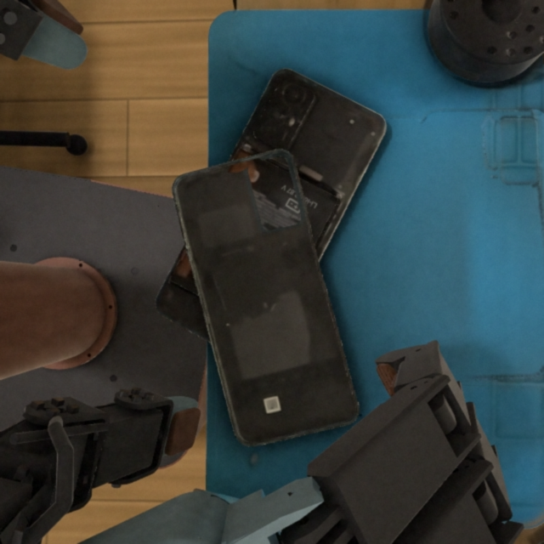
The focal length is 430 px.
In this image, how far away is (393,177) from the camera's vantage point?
0.258 meters

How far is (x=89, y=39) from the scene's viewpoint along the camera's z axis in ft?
3.448

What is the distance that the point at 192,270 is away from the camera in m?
0.246

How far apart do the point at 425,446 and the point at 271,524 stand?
0.047 metres

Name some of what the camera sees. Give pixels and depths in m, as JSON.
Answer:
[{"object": "dark grey phone cover", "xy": [235, 270], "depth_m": 0.248}, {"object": "open black phone", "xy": [331, 146], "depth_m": 0.250}]

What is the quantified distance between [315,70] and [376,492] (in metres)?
0.238

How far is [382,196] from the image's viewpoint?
258mm

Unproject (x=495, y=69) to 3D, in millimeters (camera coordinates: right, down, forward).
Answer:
(125, -113, 240)

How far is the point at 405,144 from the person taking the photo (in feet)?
0.848

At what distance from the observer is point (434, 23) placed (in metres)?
0.247

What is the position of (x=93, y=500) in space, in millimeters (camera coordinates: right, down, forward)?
(-417, 531, 1004)

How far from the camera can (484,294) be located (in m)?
0.253

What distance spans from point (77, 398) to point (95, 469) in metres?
0.667

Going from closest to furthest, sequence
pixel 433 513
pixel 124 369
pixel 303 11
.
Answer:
pixel 433 513 < pixel 303 11 < pixel 124 369

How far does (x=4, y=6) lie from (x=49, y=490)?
0.442ft

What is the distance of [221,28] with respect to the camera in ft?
0.872

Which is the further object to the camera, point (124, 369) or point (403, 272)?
point (124, 369)

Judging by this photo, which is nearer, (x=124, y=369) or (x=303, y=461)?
(x=303, y=461)
